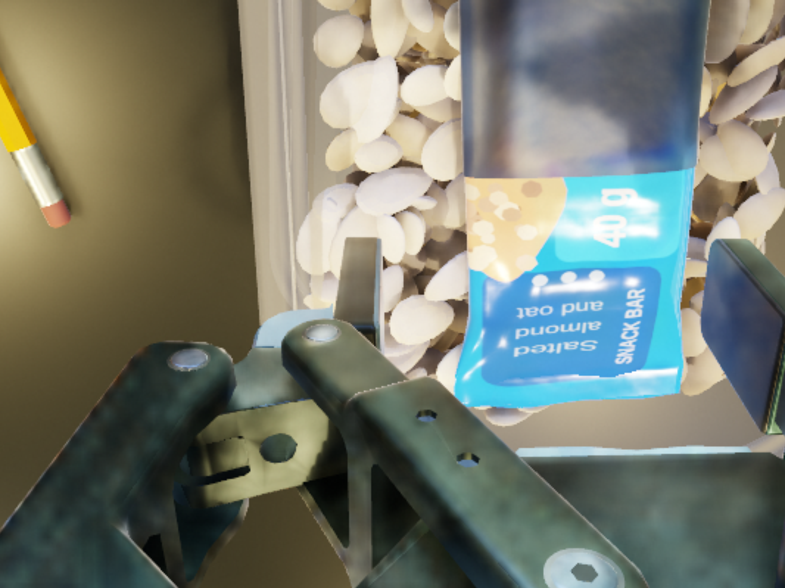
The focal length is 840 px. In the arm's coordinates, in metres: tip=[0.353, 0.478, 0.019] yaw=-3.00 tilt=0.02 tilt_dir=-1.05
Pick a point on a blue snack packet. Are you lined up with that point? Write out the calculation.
Blue snack packet: pixel (588, 72)
Where the gripper would land: (526, 224)
Error right in the picture ≈ 0.010 m
Error up in the picture ≈ 0.035 m
Picture right, in the arm's axes = (cos(yaw), sin(yaw)) = (cos(-3.00), sin(-3.00)) = (-0.990, -0.141)
Picture up, in the arm's axes = (-sin(yaw), cos(yaw)) = (0.141, -0.990)
Move = error right * picture right + error up * picture up = 0.010 * (-0.990, -0.141) + 0.035 * (0.141, -0.990) = (-0.005, -0.036) m
Target = tip + move = (0.353, 0.478) + (-0.005, -0.036) = (0.348, 0.442) m
Length of the move = sqrt((-0.005)^2 + (-0.036)^2) = 0.036 m
Lined up (within 0.02 m)? 0.036 >= 0.02, so no
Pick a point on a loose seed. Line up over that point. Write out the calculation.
Loose seed: pixel (452, 279)
Where the gripper would land: (526, 224)
Error right in the picture ≈ -0.017 m
Error up in the picture ≈ -0.017 m
Picture right, in the arm's axes = (cos(yaw), sin(yaw)) = (cos(-3.00), sin(-3.00)) = (-0.990, -0.141)
Picture up, in the arm's axes = (-sin(yaw), cos(yaw)) = (0.141, -0.990)
Move = error right * picture right + error up * picture up = -0.017 * (-0.990, -0.141) + (-0.017) * (0.141, -0.990) = (0.014, 0.019) m
Target = tip + move = (0.353, 0.478) + (0.014, 0.019) = (0.367, 0.497) m
Length of the move = sqrt(0.014^2 + 0.019^2) = 0.024 m
Lined up to begin with (within 0.02 m)? 0.024 >= 0.02, so no
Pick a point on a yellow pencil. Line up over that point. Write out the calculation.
Yellow pencil: pixel (22, 156)
Where the gripper would land: (526, 224)
Error right in the picture ≈ -0.135 m
Error up in the picture ≈ 0.000 m
Picture right, in the arm's axes = (cos(yaw), sin(yaw)) = (cos(-3.00), sin(-3.00)) = (-0.990, -0.141)
Picture up, in the arm's axes = (-sin(yaw), cos(yaw)) = (0.141, -0.990)
Move = error right * picture right + error up * picture up = -0.135 * (-0.990, -0.141) + 0.000 * (0.141, -0.990) = (0.134, 0.019) m
Target = tip + move = (0.353, 0.478) + (0.134, 0.019) = (0.487, 0.497) m
Length of the move = sqrt(0.134^2 + 0.019^2) = 0.135 m
Lined up to begin with (within 0.02 m)? 0.135 >= 0.02, so no
